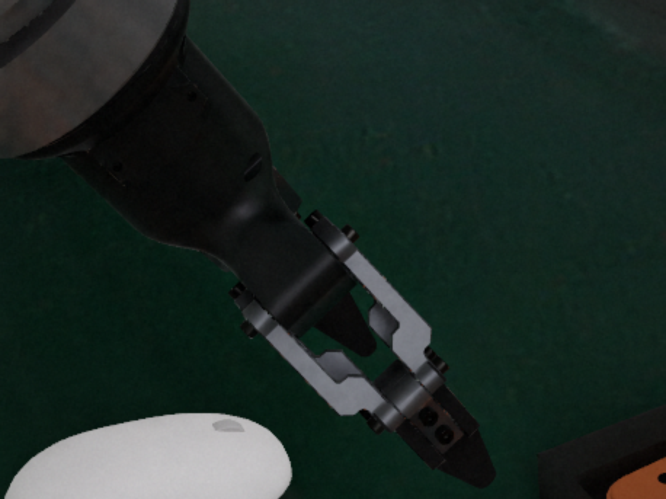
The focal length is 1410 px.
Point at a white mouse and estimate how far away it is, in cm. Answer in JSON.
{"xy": [58, 496], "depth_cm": 52.5}
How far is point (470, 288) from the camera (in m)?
0.69
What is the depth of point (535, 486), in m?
0.56
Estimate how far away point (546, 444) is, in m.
0.58
